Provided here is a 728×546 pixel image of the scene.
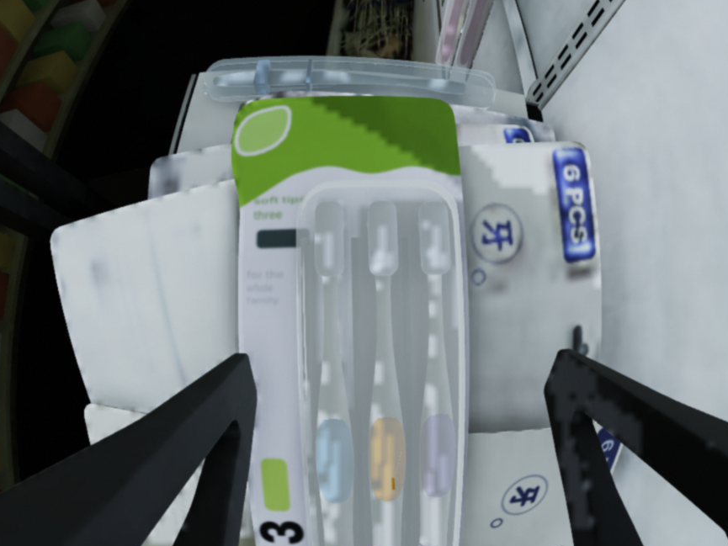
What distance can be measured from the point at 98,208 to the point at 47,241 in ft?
0.528

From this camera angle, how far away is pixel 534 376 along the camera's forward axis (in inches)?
5.91

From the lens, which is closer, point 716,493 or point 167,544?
point 716,493

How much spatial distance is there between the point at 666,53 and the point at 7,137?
32.71 inches

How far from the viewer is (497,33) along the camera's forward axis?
36.2 cm

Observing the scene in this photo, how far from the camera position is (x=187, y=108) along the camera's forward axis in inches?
10.01

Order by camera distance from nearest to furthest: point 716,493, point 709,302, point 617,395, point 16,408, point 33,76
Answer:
1. point 716,493
2. point 617,395
3. point 709,302
4. point 33,76
5. point 16,408

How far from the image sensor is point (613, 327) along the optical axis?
7.03 inches

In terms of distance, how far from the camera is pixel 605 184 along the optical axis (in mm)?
192

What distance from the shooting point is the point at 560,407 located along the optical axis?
76mm

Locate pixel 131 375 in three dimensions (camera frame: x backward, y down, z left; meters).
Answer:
(-0.135, 0.042, 0.097)

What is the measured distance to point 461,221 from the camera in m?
0.130

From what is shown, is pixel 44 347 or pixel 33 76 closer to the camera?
pixel 33 76

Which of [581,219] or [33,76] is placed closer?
[581,219]

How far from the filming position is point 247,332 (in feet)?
0.399

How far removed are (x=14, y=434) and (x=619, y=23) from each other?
208.6 centimetres

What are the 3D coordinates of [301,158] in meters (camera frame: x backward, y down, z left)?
(-0.130, -0.041, 0.022)

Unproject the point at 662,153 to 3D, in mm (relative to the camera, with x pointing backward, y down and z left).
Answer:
(-141, -60, -146)

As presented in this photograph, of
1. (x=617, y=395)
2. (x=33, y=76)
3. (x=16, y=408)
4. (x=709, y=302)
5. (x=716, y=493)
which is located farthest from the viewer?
(x=16, y=408)

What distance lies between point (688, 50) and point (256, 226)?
20.8 centimetres

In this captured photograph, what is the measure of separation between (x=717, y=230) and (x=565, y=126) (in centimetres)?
15.6

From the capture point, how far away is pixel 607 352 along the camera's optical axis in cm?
18.1

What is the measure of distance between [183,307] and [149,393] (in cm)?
4.3
